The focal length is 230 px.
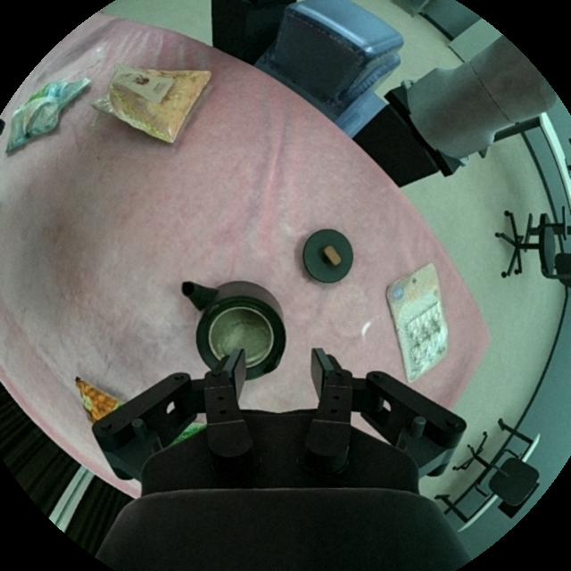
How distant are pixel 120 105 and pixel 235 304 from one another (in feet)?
0.847

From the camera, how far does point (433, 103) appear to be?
0.688ft

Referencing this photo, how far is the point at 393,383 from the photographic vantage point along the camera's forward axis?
0.092m

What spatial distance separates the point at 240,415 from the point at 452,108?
1.311ft

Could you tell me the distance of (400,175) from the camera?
1.215 feet

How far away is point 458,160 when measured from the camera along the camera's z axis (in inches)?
10.82

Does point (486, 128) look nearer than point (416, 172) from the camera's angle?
Yes

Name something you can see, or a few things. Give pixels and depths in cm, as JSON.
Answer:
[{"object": "black teapot", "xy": [223, 319], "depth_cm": 24.1}, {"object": "dark lid", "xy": [327, 258], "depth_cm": 23.9}]

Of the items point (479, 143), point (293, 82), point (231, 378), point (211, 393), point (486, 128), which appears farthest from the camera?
point (293, 82)

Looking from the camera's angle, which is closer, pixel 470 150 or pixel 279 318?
pixel 279 318

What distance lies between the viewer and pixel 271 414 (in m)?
0.078

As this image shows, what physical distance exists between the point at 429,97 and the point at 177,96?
1.129 ft

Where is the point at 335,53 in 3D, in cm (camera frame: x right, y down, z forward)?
(9.2, -42.1, 25.6)

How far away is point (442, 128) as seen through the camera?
0.748 ft

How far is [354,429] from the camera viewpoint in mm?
65

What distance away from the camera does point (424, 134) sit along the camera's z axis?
256 millimetres

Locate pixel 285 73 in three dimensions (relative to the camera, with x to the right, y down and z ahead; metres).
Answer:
(0.001, -0.481, 0.362)

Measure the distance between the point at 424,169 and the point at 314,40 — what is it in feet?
1.047
